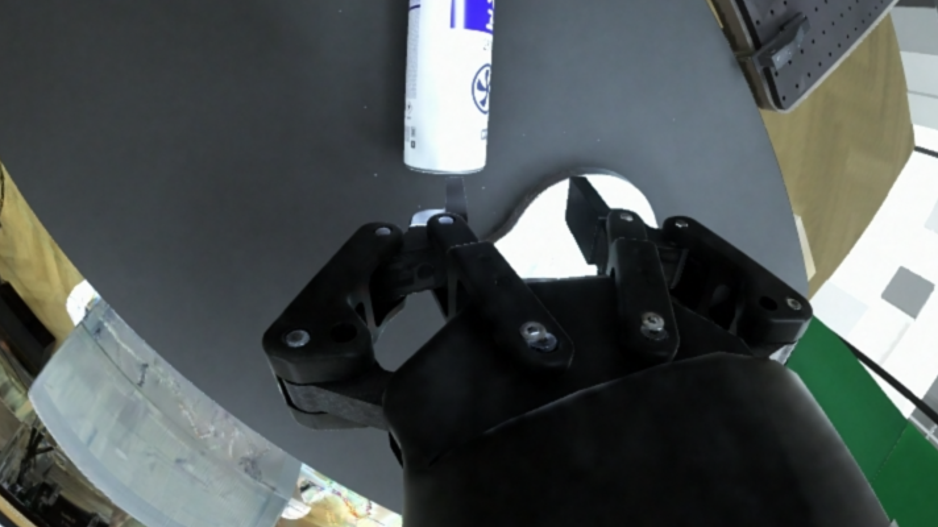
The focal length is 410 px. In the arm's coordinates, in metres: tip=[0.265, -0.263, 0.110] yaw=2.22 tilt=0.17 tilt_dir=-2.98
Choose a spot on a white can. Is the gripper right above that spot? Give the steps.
White can: at (453, 95)
Where the gripper would land: (473, 152)
Gap right in the picture ≈ -0.014 m
Gap up in the picture ≈ 0.039 m
Picture right, in the arm's axes = (cos(yaw), sin(yaw)) = (cos(2.22), sin(2.22)) = (-0.605, 0.797)
Picture up, in the arm's axes = (-sin(yaw), cos(yaw)) = (-0.797, -0.605)
Move = gap right × picture right + gap up × picture up = -0.014 × (-0.605, 0.797) + 0.039 × (-0.797, -0.605) = (-0.023, -0.035) m
Target = tip + move = (0.265, -0.263) + (-0.023, -0.035) = (0.242, -0.298) m
Distance to move = √((-0.023)² + (-0.035)²) = 0.042 m
Lined up (within 0.02 m)? 0.042 ≥ 0.02, so no
